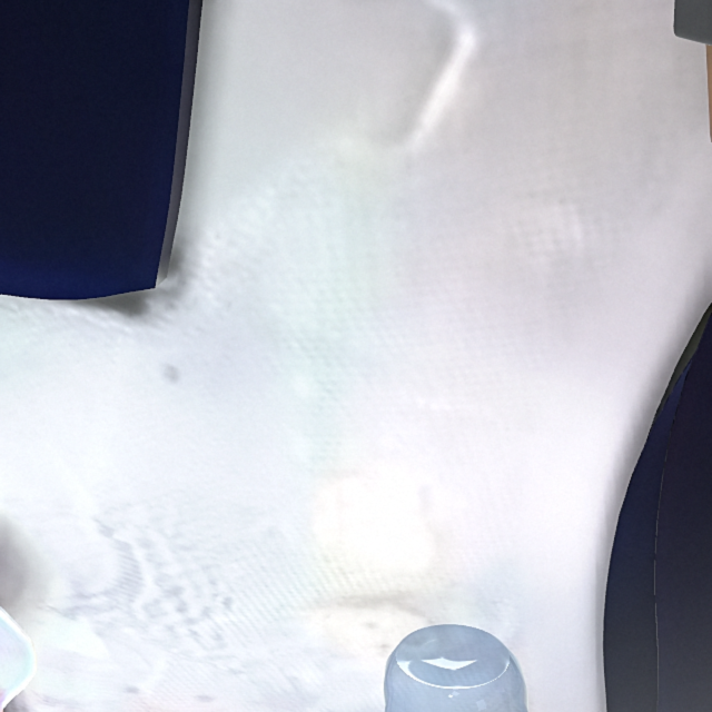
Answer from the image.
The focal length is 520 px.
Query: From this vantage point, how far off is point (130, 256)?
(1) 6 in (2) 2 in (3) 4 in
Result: (1) 6 in
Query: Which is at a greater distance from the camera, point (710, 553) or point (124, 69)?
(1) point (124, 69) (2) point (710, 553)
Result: (2) point (710, 553)
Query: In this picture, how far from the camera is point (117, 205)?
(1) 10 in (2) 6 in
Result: (2) 6 in
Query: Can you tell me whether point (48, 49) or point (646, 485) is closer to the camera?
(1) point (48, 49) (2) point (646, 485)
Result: (1) point (48, 49)
